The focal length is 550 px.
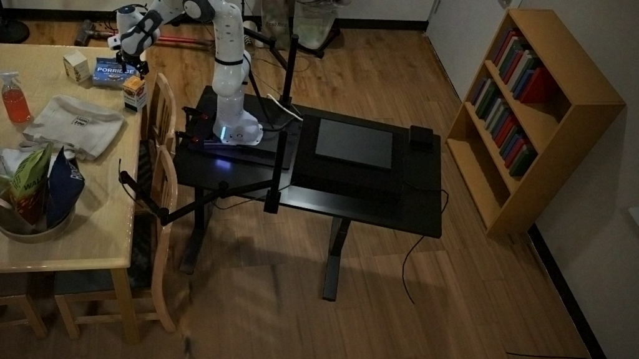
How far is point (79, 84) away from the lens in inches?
103.81

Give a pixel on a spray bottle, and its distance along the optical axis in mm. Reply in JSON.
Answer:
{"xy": [14, 100], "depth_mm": 2323}

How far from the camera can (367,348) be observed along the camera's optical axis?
9.224ft

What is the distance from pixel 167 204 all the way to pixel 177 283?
71.1cm

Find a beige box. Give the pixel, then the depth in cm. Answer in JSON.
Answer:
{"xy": [73, 61], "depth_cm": 256.5}

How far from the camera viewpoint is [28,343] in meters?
2.555

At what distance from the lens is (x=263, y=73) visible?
407.6 cm

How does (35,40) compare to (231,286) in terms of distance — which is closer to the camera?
(231,286)

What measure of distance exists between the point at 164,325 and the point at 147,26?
4.569 feet

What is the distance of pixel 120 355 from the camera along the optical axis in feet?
8.492

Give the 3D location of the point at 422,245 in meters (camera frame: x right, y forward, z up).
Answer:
(0.618, 3.293, -0.394)

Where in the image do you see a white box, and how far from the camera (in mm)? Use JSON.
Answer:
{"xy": [132, 105], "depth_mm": 2559}

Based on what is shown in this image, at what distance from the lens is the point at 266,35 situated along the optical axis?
4181 mm

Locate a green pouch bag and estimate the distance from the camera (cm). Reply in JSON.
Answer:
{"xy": [28, 204], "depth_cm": 200.3}

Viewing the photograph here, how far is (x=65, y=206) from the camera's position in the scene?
200.1cm

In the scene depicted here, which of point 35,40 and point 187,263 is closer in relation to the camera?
point 187,263

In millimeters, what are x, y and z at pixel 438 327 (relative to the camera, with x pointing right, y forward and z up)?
(638, 2955, -796)

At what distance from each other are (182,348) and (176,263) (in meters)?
0.478

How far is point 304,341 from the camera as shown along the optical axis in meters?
2.780

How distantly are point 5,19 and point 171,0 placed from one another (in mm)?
2440

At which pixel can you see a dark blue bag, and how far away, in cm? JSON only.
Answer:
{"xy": [62, 192], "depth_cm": 195.5}

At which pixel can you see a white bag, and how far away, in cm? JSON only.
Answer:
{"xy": [82, 118], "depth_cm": 244.8}

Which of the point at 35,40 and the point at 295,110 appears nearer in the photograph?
the point at 295,110
